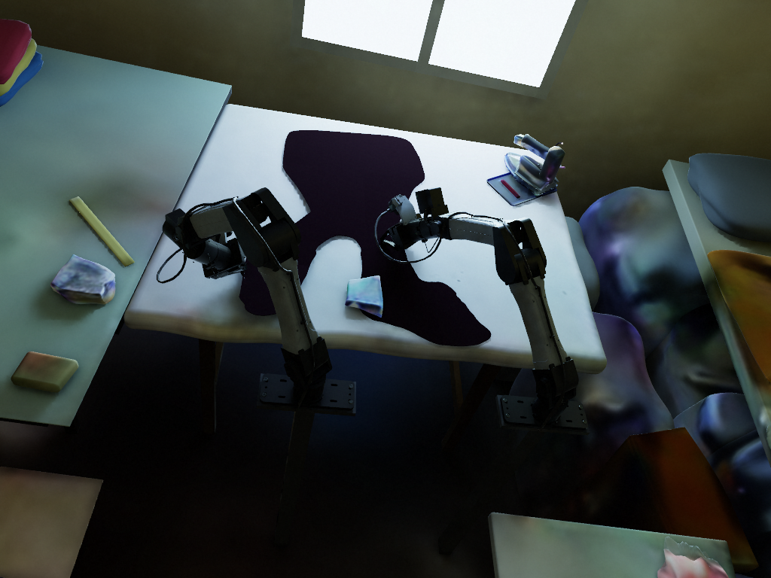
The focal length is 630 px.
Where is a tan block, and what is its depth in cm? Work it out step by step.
Location: (47, 374)
Opposite edges: (41, 389), (47, 354)
Span in pixels = √((47 − 41)² + (389 − 354)²) = 36 px
Actual span ≈ 7.5 cm
Depth = focal length × actual span / span in pixels = 630 × 7.5 / 36 = 131.2 cm
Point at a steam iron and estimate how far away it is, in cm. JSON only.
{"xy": [546, 181], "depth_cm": 198.9}
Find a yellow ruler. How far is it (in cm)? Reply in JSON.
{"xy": [125, 262], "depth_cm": 152.7}
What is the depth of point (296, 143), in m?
1.955
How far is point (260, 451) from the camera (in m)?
2.181
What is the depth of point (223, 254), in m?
1.407
